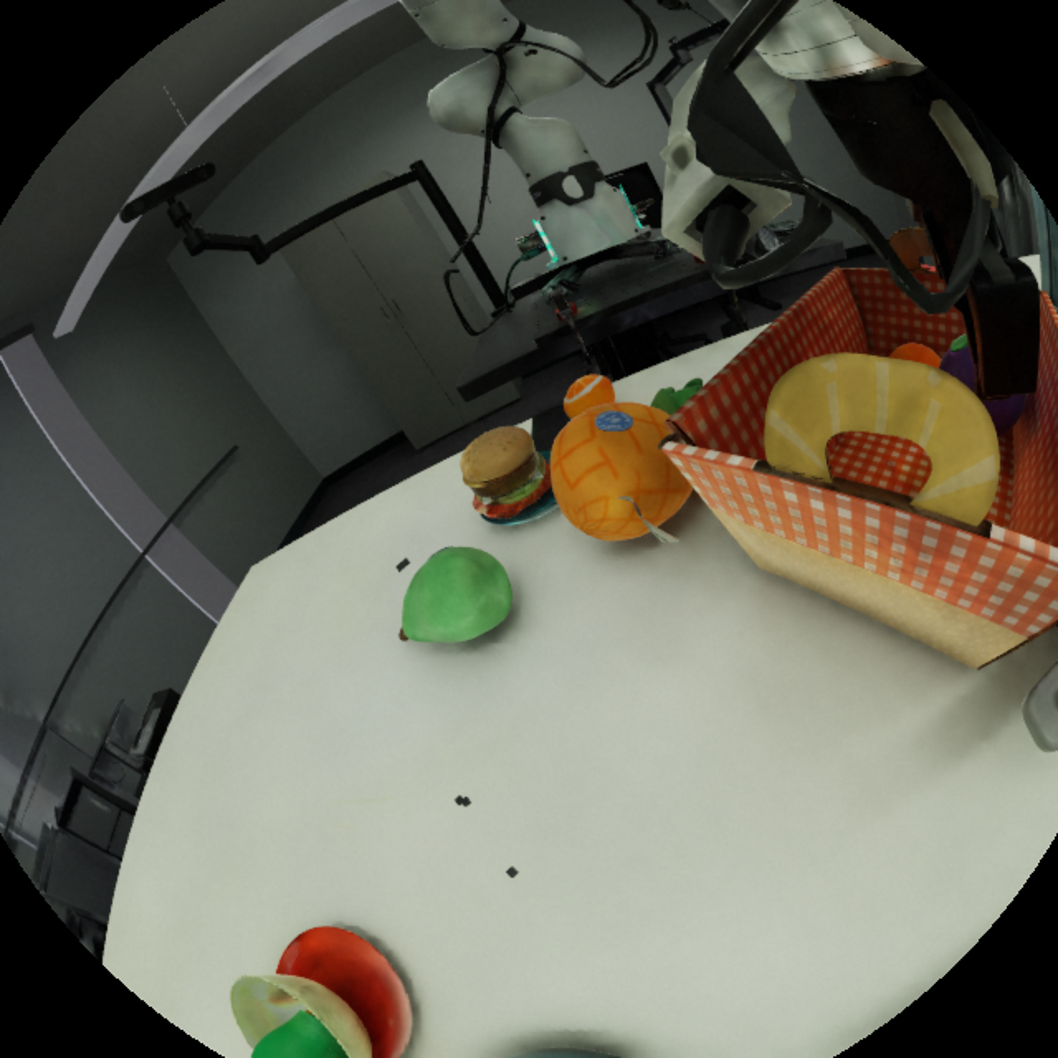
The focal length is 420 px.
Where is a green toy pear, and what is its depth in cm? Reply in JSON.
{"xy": [458, 609], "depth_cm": 23.4}
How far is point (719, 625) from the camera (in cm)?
19.9
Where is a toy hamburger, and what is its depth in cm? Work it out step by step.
Location: (503, 488)
Endpoints: (480, 436), (524, 507)
Apparent span = √((524 − 480)² + (507 − 436)²) = 84 px
Real span ≈ 7.1 cm
Depth = focal length × real span / apparent span = 420 × 7.1 / 84 = 35.5 cm
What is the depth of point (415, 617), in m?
0.263
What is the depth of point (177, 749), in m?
0.357
